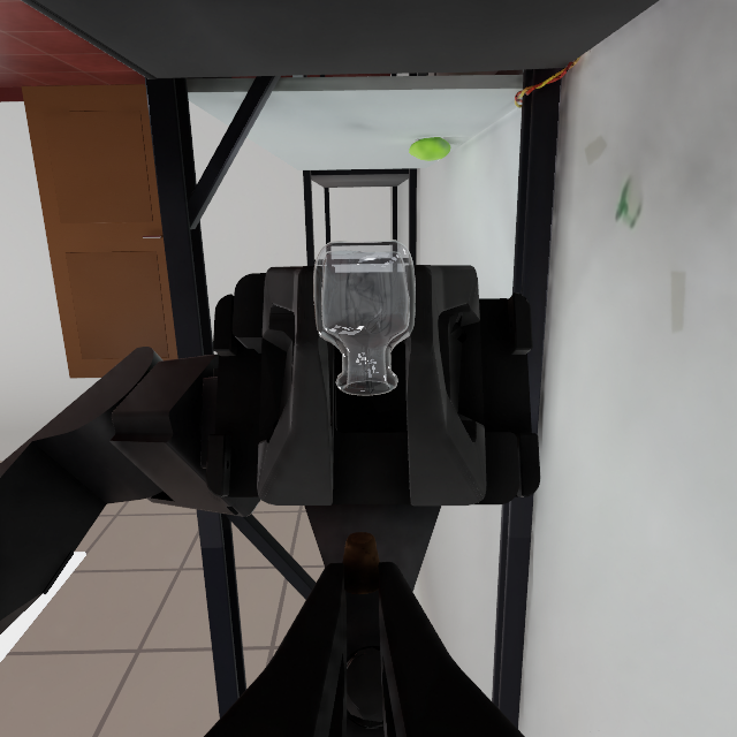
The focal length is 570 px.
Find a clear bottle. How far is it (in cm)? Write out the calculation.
Position in the image: (377, 313)
Edges: (364, 239), (364, 394)
Span in pixels = 394 - 239 = 155 px
Actual span: about 2.4 cm
Depth = focal length * actual span / span in pixels = 570 * 2.4 / 155 = 8.8 cm
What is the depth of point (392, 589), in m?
0.091
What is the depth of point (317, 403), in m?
0.104
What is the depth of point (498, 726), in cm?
5.8
